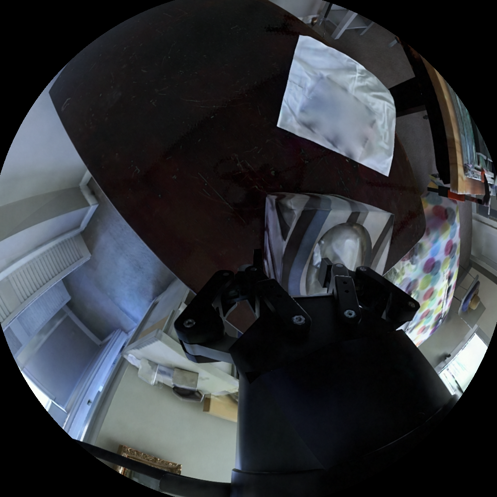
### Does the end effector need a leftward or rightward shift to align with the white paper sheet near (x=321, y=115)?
Right, no doubt.

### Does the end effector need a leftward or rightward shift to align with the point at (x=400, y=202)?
Right, no doubt.

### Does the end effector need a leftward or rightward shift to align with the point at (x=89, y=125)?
Left, no doubt.

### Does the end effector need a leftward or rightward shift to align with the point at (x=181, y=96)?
Left, no doubt.

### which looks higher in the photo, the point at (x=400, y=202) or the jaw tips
In the photo, the point at (x=400, y=202) appears higher than the jaw tips.

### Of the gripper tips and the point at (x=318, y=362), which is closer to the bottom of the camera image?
The point at (x=318, y=362) is closer to the bottom edge than the gripper tips.

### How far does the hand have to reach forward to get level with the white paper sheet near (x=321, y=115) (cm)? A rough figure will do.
I'd say 10 centimetres.

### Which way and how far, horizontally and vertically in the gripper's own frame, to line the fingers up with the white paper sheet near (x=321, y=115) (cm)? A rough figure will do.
You'd move 7 centimetres to the right and 18 centimetres up.

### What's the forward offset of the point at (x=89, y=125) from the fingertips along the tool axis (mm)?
Roughly 91 millimetres ahead of the tips.

